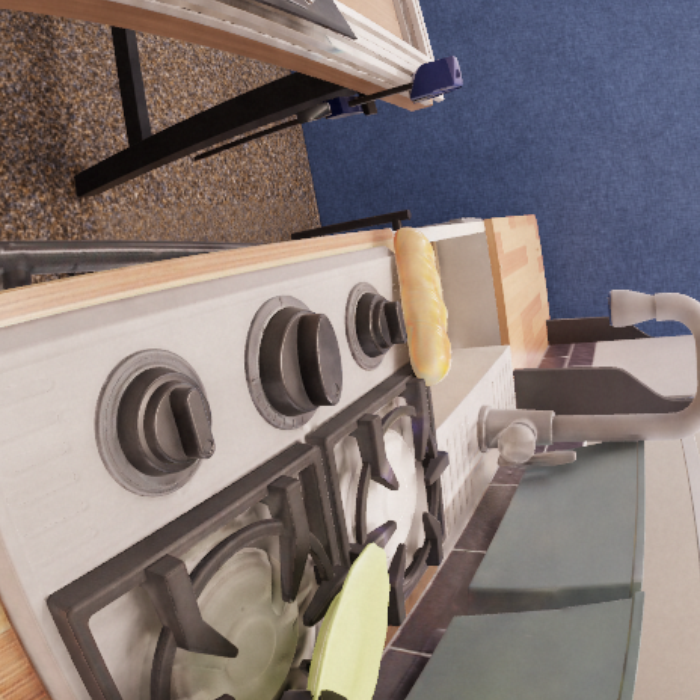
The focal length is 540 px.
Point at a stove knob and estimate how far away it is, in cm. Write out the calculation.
Location: (174, 409)
Edges: (139, 372), (185, 468)
Size in the image = sqrt((185 - 139)**2 + (468 - 372)**2) = 106 px
Real size ~ 3.4 cm
Depth = focal length * real size / size in the image = 540 * 3.4 / 106 = 17.3 cm
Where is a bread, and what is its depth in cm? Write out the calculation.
Location: (414, 249)
Edges: (412, 227), (436, 382)
Size in the image = sqrt((436 - 412)**2 + (382 - 227)**2) = 157 px
Real size ~ 9.9 cm
Depth = focal length * real size / size in the image = 540 * 9.9 / 157 = 34.1 cm
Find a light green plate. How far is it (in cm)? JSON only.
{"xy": [356, 613], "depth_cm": 19.9}
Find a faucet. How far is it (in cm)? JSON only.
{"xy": [625, 302], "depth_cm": 43.4}
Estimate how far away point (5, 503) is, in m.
0.128
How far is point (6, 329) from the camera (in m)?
0.139
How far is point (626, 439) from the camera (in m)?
0.435
